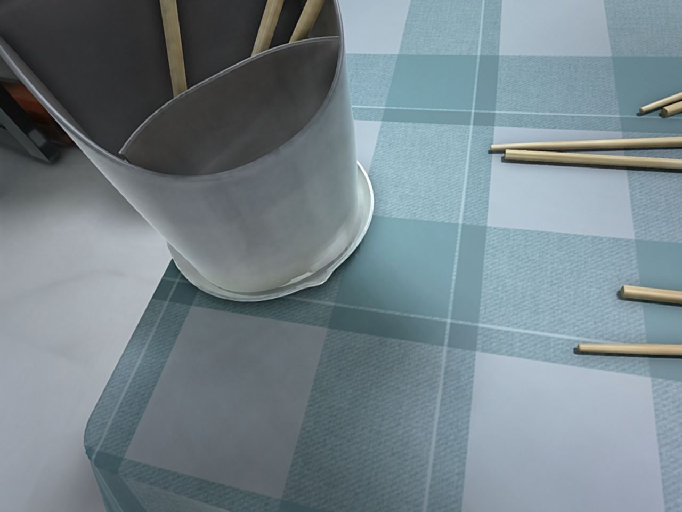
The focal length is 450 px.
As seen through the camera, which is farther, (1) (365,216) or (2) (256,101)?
(1) (365,216)

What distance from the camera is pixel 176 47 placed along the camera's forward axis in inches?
6.81

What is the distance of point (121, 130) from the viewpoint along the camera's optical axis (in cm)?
19.5

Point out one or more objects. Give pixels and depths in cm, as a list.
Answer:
- chopstick (172,17): 16.4 cm

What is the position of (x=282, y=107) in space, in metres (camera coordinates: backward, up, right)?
(-0.188, 0.062, -0.024)

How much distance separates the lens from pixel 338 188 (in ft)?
0.669

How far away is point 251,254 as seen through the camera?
0.659ft

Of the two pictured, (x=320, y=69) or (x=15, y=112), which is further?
(x=15, y=112)

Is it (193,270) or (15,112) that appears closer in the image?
(193,270)

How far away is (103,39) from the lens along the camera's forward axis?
6.59 inches

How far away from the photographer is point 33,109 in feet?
3.146

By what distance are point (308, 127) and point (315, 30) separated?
69 mm

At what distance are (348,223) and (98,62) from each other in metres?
0.128

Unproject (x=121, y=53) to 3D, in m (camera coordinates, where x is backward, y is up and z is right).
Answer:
(-0.174, 0.078, -0.084)

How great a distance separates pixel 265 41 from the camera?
7.13 inches

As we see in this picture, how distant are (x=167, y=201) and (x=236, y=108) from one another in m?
0.045

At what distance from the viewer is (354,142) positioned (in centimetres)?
21.0
